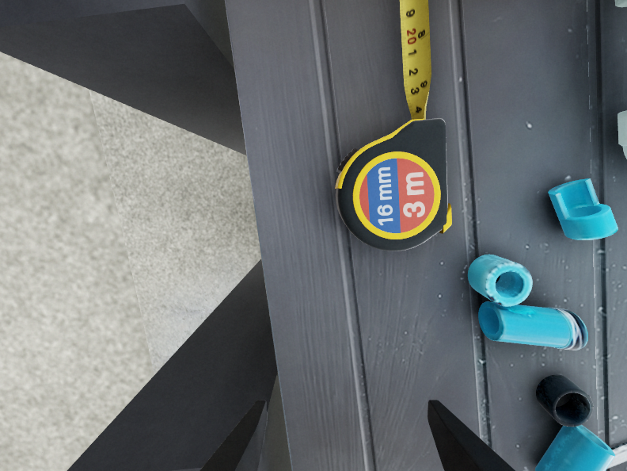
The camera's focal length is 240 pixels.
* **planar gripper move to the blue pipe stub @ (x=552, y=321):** 118 mm to the right, 25 mm up
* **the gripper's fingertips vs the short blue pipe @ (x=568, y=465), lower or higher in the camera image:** higher
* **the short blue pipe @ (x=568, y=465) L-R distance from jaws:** 137 mm to the right
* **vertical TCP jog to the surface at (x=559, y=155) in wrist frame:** 119 mm up
